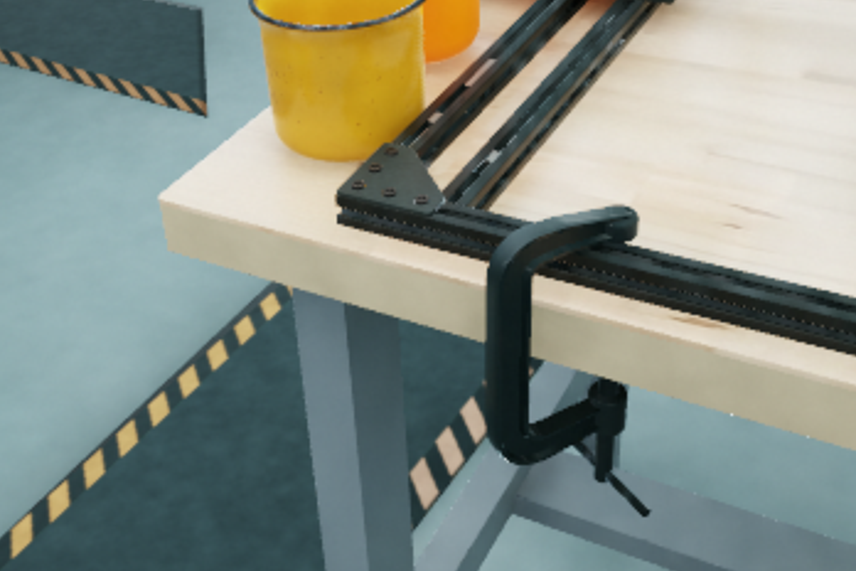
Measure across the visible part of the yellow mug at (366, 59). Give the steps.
Real size ≈ 9.7 cm
Edges: (263, 59), (423, 59)
Size in pixels = 423 - 263 = 160 px
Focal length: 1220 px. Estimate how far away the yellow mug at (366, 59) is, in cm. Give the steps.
Distance from the camera = focal length * real size / size in pixels = 1220 * 9.7 / 160 = 74.0 cm
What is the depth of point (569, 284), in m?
0.63
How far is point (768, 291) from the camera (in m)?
0.59
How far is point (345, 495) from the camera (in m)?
0.89
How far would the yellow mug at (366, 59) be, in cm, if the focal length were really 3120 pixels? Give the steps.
Distance from the camera = focal length * real size / size in pixels = 3120 * 9.7 / 160 = 189.1 cm
